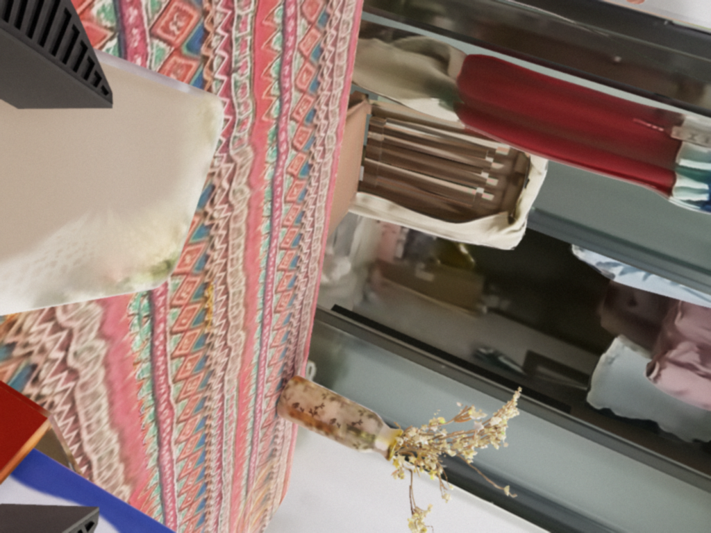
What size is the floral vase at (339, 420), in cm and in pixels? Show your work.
Physical size ≈ 18.7 cm
Endpoints: (282, 392), (394, 447)
Size in pixels = √((394 - 282)² + (447 - 392)²) = 125 px
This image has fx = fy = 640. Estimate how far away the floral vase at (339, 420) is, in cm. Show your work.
Distance from the camera = focal length × physical size / size in pixels = 640 × 18.7 / 125 = 95.7 cm
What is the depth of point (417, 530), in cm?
96.9
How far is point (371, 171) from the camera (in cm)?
188.7
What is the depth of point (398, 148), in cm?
180.9
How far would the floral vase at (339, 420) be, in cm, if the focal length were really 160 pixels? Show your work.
Distance from the camera = focal length × physical size / size in pixels = 160 × 18.7 / 125 = 23.9 cm
